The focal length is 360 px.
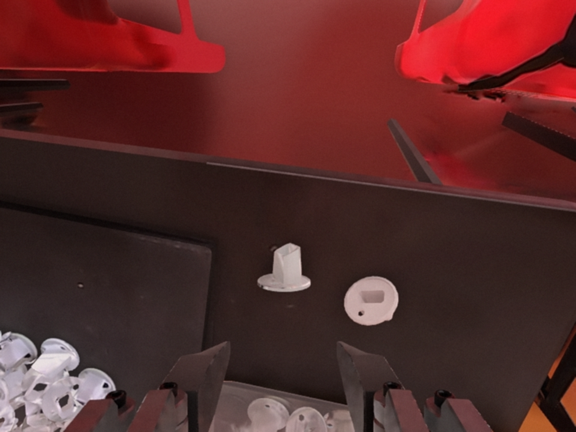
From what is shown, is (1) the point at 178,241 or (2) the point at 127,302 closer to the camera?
(1) the point at 178,241

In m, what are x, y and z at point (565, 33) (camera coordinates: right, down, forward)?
(0.297, -0.196, 0.391)

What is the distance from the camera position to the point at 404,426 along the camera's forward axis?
7.6 cm

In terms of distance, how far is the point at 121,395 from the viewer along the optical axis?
0.314 ft

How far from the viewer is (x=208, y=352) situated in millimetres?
138

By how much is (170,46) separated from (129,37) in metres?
0.120

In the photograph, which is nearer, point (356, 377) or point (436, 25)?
point (356, 377)

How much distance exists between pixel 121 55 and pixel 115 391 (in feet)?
1.864

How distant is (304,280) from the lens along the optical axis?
23.2 cm

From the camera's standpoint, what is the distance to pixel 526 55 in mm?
406

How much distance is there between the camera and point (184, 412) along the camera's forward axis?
0.328 feet

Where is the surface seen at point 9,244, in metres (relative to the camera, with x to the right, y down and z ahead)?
(-0.205, 0.021, 0.269)

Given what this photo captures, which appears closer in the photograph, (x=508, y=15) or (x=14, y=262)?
(x=14, y=262)

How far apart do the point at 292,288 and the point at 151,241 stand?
10.2cm

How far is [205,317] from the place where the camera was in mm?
265

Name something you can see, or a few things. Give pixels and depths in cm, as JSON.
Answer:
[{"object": "white plastic flanged disc", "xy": [370, 290], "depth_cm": 23.1}, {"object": "white cap", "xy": [289, 257], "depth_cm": 22.2}]

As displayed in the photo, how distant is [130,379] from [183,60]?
0.610 metres

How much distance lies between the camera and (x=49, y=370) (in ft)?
0.937
